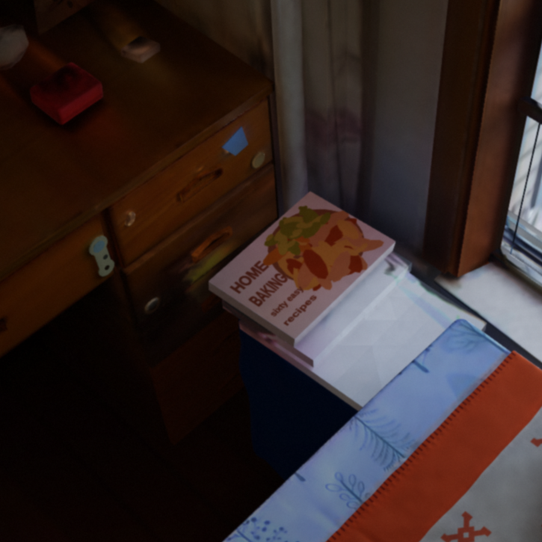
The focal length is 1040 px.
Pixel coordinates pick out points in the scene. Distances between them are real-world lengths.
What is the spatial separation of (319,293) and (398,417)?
1.008 ft

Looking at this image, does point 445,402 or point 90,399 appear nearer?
point 445,402

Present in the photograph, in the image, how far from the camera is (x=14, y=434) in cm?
222.7

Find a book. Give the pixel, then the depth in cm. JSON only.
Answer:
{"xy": [344, 247], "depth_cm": 167.1}

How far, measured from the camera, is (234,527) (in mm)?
2075

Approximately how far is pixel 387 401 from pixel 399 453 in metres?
0.078

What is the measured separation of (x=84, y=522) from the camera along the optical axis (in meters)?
2.099

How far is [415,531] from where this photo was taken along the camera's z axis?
127.7 centimetres

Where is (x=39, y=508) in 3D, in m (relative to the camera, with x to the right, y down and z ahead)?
(-0.470, 0.484, 2.123)

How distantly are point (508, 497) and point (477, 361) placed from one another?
0.200 meters

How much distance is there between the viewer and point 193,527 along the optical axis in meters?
2.080

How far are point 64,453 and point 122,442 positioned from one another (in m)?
0.124

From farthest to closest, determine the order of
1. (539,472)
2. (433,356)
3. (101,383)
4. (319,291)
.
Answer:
(101,383), (319,291), (433,356), (539,472)

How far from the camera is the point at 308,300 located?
1612 millimetres

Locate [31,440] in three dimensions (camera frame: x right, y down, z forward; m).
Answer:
(-0.510, 0.361, 2.216)

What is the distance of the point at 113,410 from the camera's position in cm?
224.9

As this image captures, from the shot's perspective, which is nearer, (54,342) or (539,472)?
(539,472)

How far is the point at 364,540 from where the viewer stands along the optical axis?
1.274m
